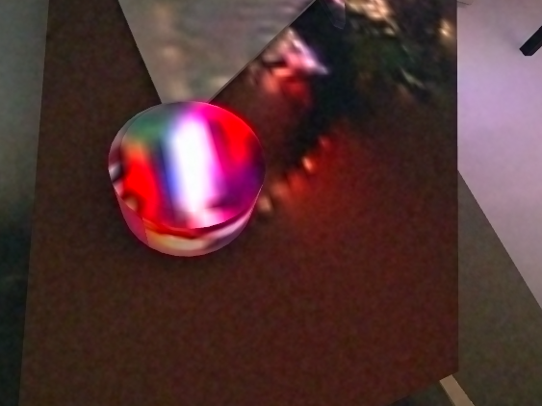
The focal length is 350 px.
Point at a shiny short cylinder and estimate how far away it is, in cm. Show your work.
Location: (218, 164)
Edge pixels: (166, 103), (215, 250)
Size in the image = √((215 − 166)² + (250 − 103)²) = 155 px
True size ≈ 4.7 cm
Depth = focal length × true size ÷ size in the image = 350 × 4.7 ÷ 155 = 10.6 cm
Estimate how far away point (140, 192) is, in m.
0.09
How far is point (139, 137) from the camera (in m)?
0.10
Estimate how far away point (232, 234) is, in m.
0.11
